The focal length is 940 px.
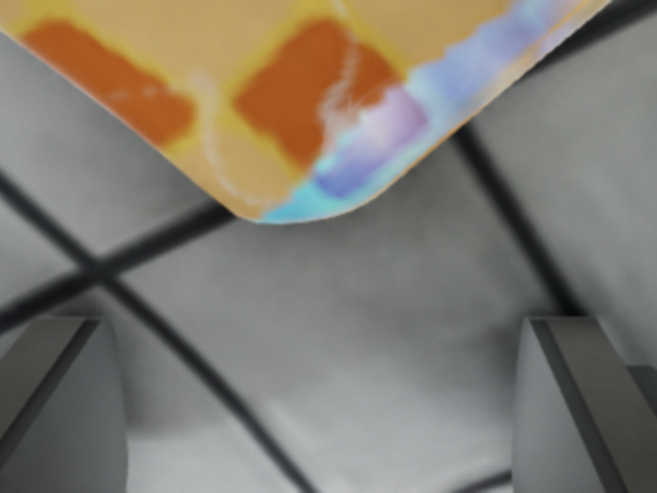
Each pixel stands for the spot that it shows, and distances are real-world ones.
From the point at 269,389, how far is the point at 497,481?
2.9cm

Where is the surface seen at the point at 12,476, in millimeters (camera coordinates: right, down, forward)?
(-23, 17, 70)

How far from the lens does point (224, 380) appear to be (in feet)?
0.339

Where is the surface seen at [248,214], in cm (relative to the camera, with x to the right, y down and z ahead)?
(-0.5, -0.2, 5.8)

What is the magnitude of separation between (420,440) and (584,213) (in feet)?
0.113

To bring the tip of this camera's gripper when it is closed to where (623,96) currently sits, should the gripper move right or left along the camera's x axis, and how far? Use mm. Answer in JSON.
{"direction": "right", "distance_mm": 26}

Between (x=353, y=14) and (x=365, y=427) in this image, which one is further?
(x=365, y=427)

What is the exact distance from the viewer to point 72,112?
0.269ft

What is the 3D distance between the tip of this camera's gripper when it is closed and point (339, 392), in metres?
0.009

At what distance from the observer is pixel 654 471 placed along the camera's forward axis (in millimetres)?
66

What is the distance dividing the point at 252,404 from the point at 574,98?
0.049m

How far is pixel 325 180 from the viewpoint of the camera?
0.183 ft

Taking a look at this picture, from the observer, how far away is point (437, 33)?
4.9cm

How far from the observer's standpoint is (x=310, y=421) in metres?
0.105

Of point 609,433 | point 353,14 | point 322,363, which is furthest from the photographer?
point 322,363

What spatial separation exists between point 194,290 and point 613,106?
0.044m

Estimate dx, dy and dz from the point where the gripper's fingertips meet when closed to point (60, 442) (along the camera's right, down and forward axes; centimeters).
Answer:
(-2.1, -0.1, -1.4)

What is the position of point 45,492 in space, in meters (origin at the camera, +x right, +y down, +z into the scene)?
(-0.023, 0.020, 0.077)

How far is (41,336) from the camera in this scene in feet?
0.291

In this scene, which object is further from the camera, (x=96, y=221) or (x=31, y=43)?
(x=96, y=221)

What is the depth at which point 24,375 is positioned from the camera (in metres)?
0.081

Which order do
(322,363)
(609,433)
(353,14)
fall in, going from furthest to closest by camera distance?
(322,363) > (609,433) > (353,14)

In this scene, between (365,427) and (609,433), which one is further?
(365,427)

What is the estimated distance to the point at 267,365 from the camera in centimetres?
10.1

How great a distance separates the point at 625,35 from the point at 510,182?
0.016m
